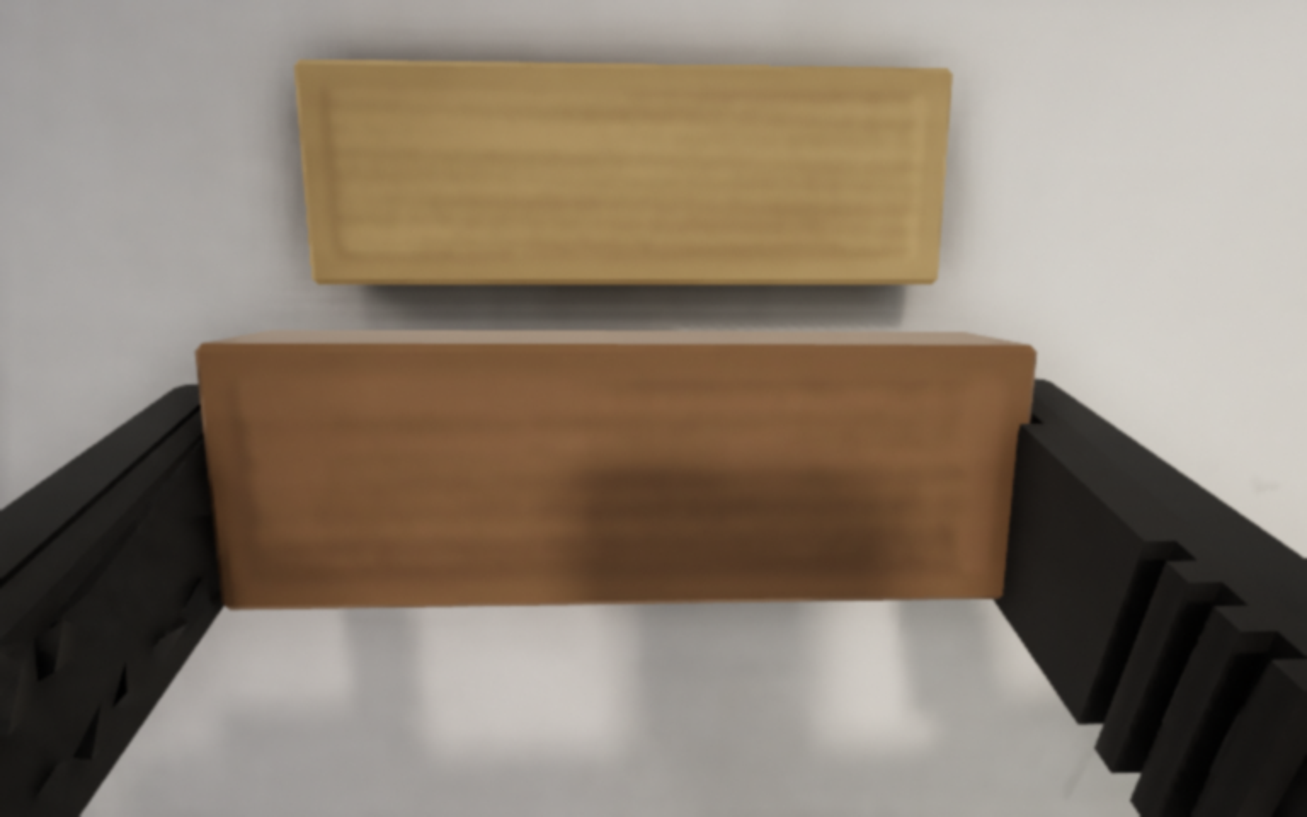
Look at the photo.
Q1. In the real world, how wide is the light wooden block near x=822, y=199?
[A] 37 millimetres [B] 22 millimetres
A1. [B]

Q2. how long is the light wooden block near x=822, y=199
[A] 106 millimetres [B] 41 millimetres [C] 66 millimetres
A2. [C]

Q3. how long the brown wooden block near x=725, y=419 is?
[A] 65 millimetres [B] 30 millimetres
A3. [A]

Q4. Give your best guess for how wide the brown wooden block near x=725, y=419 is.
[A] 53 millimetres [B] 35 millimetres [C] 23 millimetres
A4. [C]

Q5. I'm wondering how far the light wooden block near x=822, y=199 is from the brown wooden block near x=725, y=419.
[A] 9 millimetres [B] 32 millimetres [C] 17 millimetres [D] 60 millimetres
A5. [B]

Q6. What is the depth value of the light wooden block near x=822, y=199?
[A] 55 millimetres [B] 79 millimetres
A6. [B]

